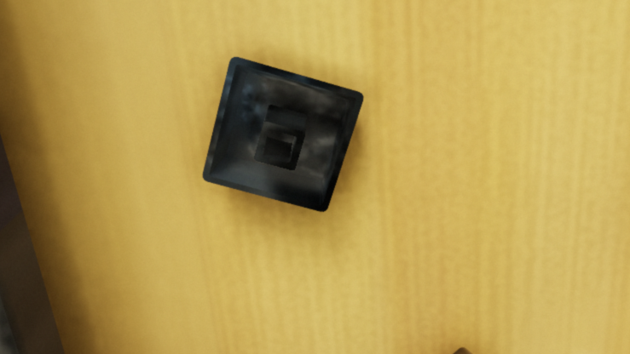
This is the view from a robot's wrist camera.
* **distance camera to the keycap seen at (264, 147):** 85 mm
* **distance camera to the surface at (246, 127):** 90 mm
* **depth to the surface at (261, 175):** 90 mm
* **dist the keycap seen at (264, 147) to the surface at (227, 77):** 11 mm
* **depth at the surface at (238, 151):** 91 mm
